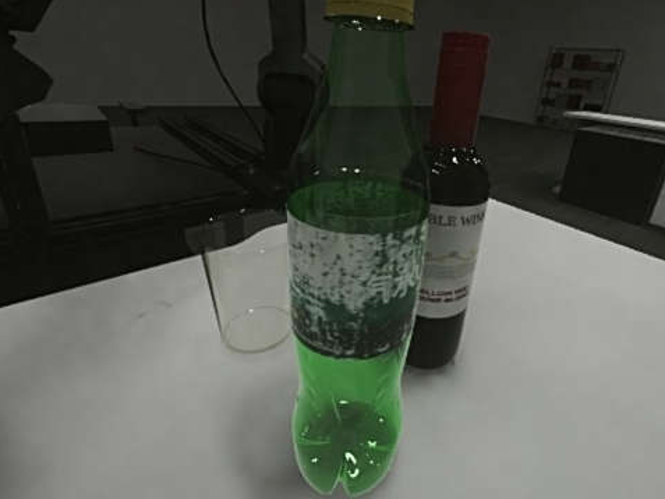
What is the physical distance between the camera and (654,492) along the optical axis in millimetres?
183

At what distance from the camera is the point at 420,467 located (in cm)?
21.1

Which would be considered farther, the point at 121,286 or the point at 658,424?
the point at 121,286

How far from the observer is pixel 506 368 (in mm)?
263

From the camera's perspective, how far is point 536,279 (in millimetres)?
362

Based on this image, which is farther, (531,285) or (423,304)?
(531,285)

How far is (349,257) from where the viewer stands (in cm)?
12.7

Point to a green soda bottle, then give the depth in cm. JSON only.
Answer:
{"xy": [368, 110], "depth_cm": 11.0}

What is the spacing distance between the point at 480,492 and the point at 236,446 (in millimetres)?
141

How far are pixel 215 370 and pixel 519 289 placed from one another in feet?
0.972

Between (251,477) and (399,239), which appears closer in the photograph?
(399,239)

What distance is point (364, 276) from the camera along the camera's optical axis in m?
0.130

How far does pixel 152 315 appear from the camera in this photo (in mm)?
339

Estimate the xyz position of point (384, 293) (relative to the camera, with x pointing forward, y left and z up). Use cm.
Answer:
(13.5, -2.4, -1.5)

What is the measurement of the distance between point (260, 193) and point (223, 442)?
1.423ft

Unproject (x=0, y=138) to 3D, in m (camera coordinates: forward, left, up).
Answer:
(0.430, 0.339, 0.129)

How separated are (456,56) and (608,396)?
0.876 ft

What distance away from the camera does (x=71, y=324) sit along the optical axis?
33.5 cm
